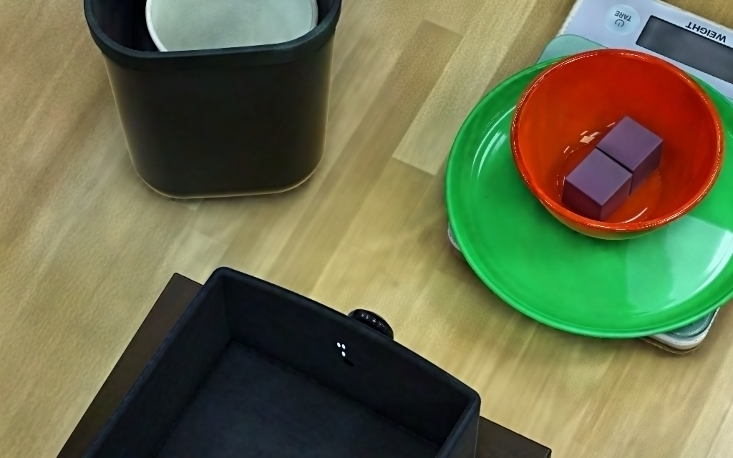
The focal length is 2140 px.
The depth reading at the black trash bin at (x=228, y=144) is 111.8 cm.
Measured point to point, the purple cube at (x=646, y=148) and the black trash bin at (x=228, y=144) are 21.9 cm apart.
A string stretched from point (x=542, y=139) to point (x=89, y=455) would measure 36.3 cm.
